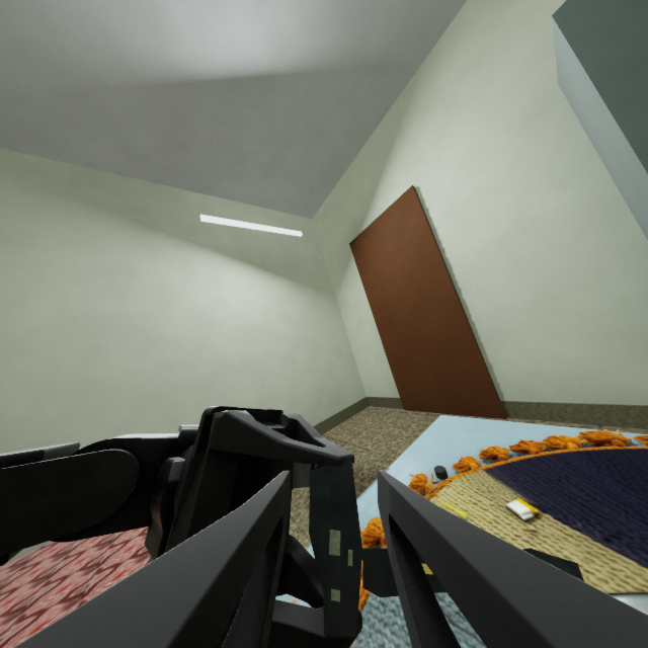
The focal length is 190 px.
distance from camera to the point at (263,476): 14.1 cm
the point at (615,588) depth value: 13.5 cm
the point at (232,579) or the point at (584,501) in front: the point at (232,579)
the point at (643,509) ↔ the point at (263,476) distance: 33.8 cm
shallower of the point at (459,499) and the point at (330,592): the point at (330,592)
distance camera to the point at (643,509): 17.3 cm
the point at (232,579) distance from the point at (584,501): 34.6 cm
